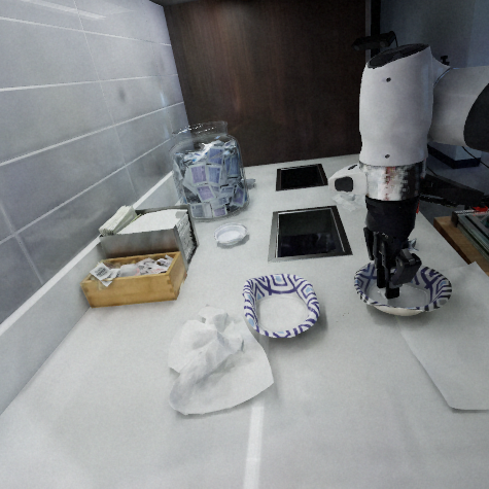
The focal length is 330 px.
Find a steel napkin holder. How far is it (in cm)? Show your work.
Location: (124, 246)
Opposite edges: (101, 247), (197, 237)
Size in the image = √((197 − 101)² + (247 − 237)²) = 97 px
True size ≈ 21.6 cm
Depth = focal length × true size / size in the image = 330 × 21.6 / 97 = 73.5 cm
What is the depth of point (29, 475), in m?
0.39
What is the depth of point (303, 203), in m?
1.02
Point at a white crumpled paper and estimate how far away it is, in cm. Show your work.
Location: (208, 381)
Opposite edges: (171, 389), (252, 335)
Size in the image = √((252 − 171)² + (389 − 335)²) = 97 px
True size ≈ 14.5 cm
Depth = focal length × true size / size in the image = 330 × 14.5 / 97 = 49.3 cm
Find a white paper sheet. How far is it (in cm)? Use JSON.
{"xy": [486, 361], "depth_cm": 43.6}
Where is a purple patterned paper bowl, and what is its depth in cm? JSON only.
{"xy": [284, 308], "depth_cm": 58.7}
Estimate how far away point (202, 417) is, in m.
0.42
